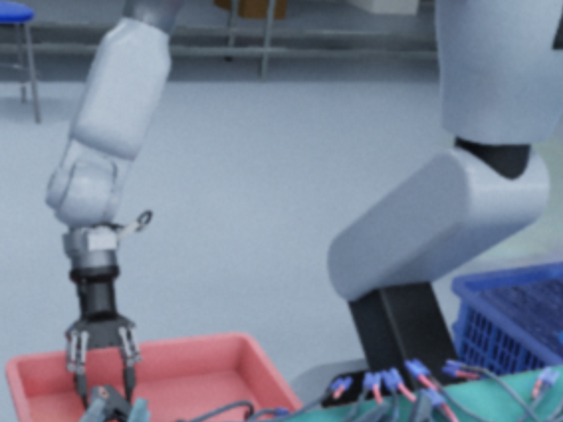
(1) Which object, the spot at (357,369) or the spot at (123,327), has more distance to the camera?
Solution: The spot at (357,369)
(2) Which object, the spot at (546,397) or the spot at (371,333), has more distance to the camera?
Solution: The spot at (371,333)
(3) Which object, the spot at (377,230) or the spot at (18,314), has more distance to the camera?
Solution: The spot at (18,314)
